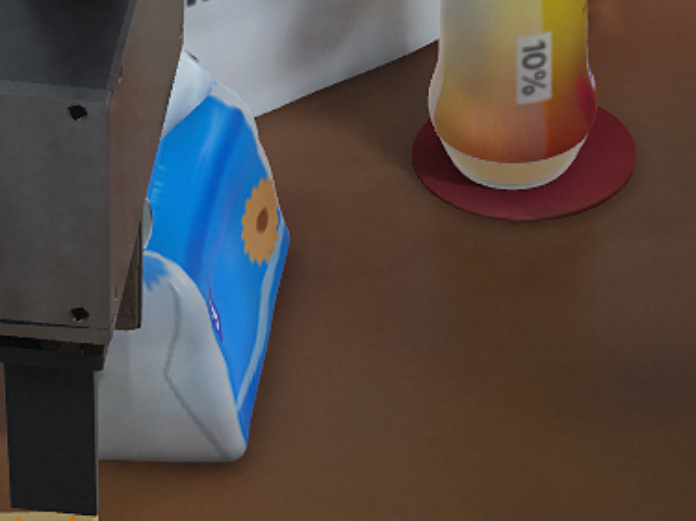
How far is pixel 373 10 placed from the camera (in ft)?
4.612

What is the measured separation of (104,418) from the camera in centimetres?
120.3

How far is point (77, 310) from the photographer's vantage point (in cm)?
88.3

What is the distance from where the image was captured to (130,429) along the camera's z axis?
3.954 feet

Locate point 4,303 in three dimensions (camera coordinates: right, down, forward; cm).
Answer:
(-9.4, 1.2, 88.3)

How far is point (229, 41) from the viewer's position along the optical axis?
1.372m

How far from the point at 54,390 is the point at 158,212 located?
0.277 metres

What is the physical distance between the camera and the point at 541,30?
4.247ft

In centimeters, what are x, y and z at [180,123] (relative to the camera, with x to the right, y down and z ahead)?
(-6.4, -5.3, 124.6)

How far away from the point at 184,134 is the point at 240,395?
0.345 ft

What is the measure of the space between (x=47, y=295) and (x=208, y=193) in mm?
353

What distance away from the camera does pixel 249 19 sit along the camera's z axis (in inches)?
53.98

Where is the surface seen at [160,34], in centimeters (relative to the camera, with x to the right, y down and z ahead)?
(-5.4, -6.6, 93.9)

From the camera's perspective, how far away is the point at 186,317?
118.0 centimetres

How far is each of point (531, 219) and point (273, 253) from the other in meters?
0.111

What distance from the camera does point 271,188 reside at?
1.296 m

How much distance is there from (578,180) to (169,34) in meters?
0.416
